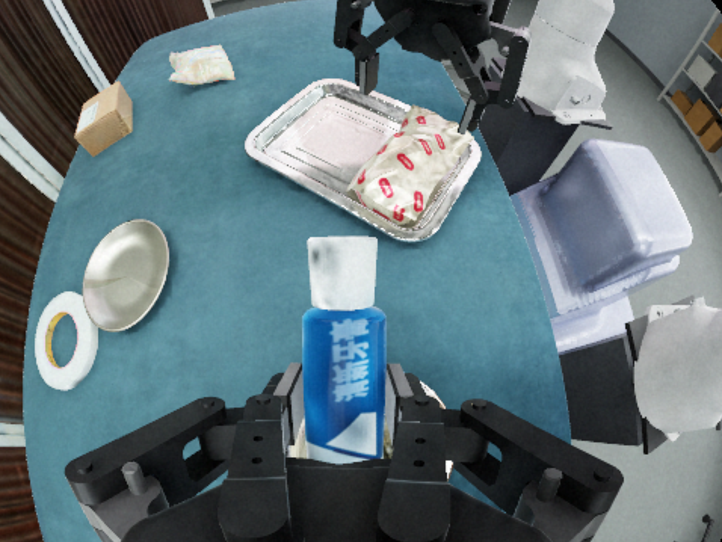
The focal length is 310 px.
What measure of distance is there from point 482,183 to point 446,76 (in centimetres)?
22.7

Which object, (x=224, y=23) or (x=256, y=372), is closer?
(x=256, y=372)

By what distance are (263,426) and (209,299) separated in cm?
24.7

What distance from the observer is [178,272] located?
0.961ft

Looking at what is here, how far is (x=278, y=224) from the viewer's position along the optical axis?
0.315 metres

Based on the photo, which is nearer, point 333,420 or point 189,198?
point 333,420

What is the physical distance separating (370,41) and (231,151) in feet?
0.788

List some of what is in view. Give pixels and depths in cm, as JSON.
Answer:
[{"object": "small plastic packet", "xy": [192, 74], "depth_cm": 39.2}, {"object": "white tape roll", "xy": [43, 335], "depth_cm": 24.3}, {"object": "round metal dish", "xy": [123, 292], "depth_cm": 28.1}, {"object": "wrapped bread loaf", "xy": [408, 174], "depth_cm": 28.6}, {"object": "brown cardboard box", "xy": [92, 126], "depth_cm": 31.9}]

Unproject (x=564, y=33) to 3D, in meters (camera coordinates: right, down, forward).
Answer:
(0.292, -0.338, 0.288)

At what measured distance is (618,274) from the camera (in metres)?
0.358

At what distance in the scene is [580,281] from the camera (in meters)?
0.431

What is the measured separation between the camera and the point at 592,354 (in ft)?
1.086

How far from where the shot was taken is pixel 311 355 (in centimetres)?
11.9

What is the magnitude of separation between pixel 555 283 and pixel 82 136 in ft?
2.709

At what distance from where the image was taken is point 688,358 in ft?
0.612

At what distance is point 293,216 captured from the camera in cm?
31.9

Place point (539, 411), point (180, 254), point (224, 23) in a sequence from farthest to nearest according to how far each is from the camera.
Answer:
point (224, 23) > point (180, 254) > point (539, 411)

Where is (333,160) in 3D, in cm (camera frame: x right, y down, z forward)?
(-3.2, -12.7, 34.5)
